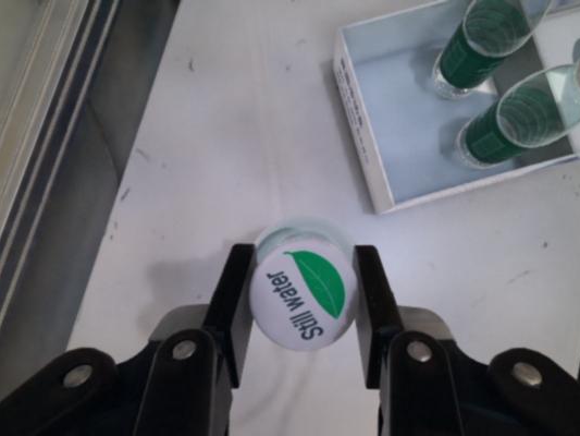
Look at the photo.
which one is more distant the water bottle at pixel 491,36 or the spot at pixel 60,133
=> My answer is the spot at pixel 60,133.
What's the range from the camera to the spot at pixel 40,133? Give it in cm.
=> That's 45.0 centimeters.
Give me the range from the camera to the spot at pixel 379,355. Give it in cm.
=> The spot at pixel 379,355 sits about 7.5 centimeters away.
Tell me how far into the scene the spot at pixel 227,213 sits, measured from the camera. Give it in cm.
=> The spot at pixel 227,213 sits about 40.6 centimeters away.
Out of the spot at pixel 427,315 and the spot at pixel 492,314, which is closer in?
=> The spot at pixel 427,315 is the nearer one.
